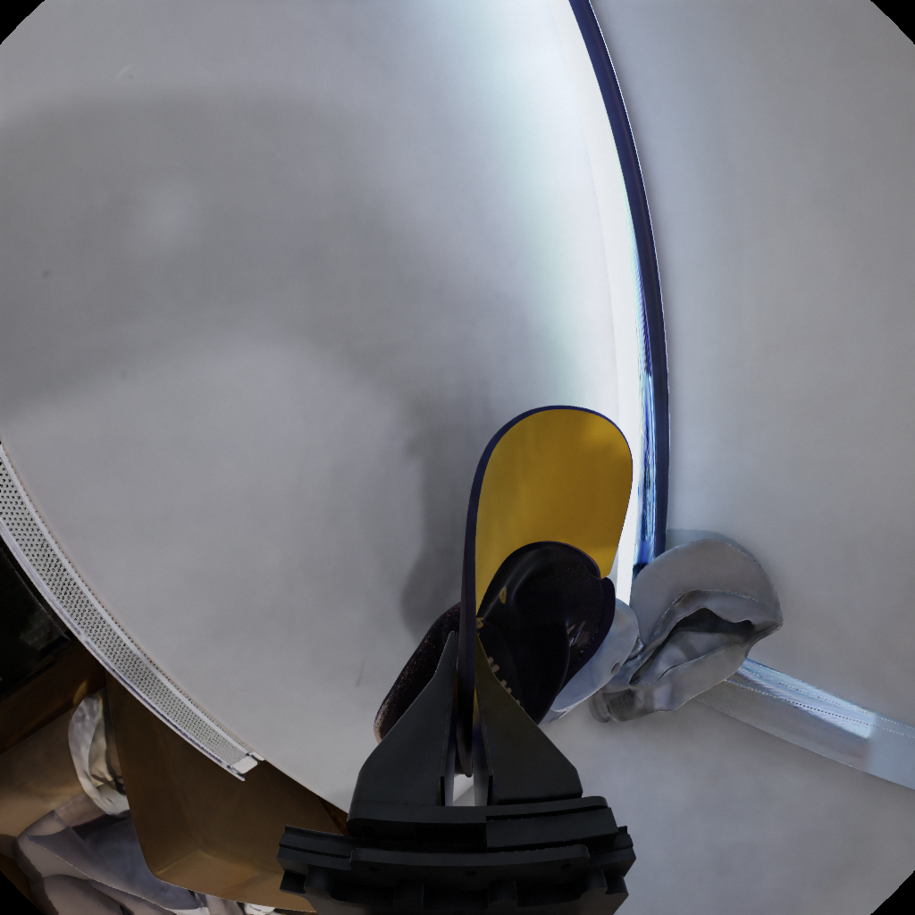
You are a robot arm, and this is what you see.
Question: In which lateral direction, left or right, does the grey hat at <705, 648> sit relative to the gripper?
Answer: right

Question: How far is the grey hat at <705, 648> in front of your fingers, counting only the direction they point? (Unit: cm)
Answer: 21.9 centimeters

